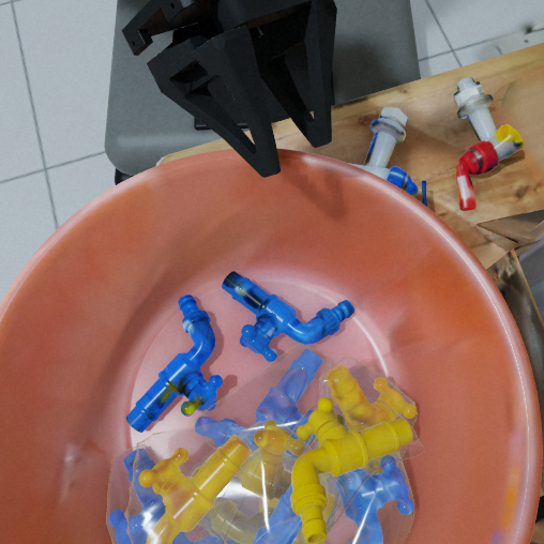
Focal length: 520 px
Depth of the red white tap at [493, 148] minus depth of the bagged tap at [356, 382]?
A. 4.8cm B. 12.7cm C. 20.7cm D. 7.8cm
D
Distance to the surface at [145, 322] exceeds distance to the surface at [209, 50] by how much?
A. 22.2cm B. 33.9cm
A
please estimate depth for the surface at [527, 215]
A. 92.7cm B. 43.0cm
B
